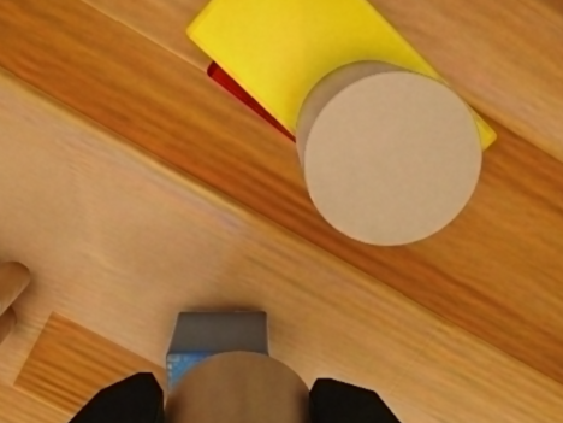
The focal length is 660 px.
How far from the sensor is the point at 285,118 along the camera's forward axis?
13.2 centimetres

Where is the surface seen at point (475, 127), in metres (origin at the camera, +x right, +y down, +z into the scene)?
(0.030, -0.013, 0.104)

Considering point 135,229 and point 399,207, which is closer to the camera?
point 399,207

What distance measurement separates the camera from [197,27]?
5.01 inches

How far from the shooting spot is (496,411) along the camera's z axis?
0.22m

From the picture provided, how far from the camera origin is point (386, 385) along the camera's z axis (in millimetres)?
216

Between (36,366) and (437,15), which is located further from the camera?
(36,366)

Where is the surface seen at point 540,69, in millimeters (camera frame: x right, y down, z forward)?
(73, -40, 189)

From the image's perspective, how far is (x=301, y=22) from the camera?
12.7 cm

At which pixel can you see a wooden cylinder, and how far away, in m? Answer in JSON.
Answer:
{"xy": [391, 172], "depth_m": 0.106}

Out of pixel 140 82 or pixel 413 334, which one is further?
pixel 413 334

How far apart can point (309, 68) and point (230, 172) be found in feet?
0.23

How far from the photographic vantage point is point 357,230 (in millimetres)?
108

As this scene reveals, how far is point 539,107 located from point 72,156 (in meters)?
0.14

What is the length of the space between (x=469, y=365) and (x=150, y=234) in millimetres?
111

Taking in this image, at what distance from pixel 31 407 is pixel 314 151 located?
16.1cm

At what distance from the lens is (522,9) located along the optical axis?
18.4 cm

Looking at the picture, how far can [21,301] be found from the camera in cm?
20.5
